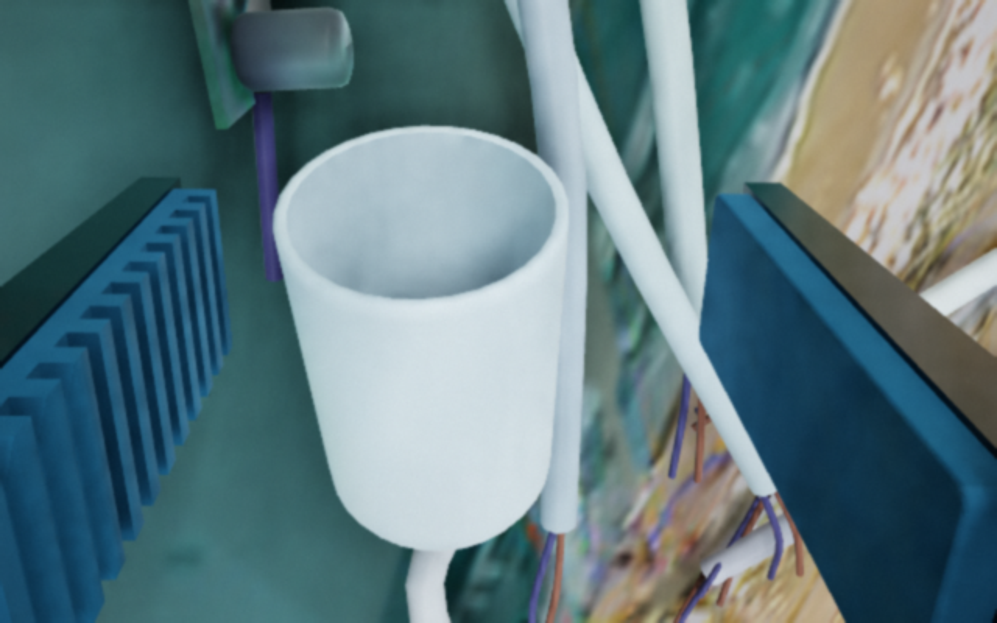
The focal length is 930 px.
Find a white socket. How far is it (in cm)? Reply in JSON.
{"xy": [405, 365], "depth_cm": 8.4}
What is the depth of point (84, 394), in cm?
5.6
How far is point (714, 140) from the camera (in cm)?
13.0
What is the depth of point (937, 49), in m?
0.138
